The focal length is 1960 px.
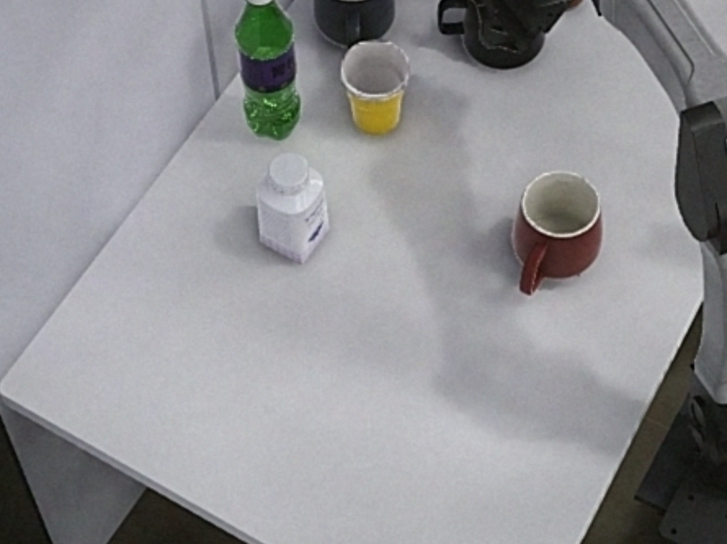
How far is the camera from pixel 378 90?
7.029ft

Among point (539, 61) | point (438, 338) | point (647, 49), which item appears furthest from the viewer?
point (539, 61)

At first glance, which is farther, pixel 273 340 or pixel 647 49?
pixel 273 340

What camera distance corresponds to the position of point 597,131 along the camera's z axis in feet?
6.977

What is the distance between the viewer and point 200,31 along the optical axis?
204.3 cm

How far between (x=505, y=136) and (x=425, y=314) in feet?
0.782

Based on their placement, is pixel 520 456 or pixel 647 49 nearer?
pixel 647 49

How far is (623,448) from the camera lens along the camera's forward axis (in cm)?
193.2

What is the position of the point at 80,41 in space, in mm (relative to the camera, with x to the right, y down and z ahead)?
(-262, -214, 1819)

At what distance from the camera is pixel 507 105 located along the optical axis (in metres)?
2.147

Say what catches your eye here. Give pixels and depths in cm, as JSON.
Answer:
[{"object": "white bottle", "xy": [280, 188], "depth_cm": 195.6}, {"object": "red cup", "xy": [566, 222], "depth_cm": 206.1}, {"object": "green soda bottle", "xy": [270, 61], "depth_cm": 199.6}, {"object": "yellow cup", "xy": [370, 69], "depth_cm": 211.3}]

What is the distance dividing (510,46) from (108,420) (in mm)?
547

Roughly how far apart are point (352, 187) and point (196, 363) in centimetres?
26.4

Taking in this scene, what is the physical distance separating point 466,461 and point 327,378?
0.167 meters

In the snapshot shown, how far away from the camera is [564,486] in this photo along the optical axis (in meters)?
1.913

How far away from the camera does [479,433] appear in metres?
1.944

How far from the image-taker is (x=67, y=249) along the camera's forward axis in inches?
78.54

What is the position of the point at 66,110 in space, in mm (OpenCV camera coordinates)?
(-281, -153, 1854)
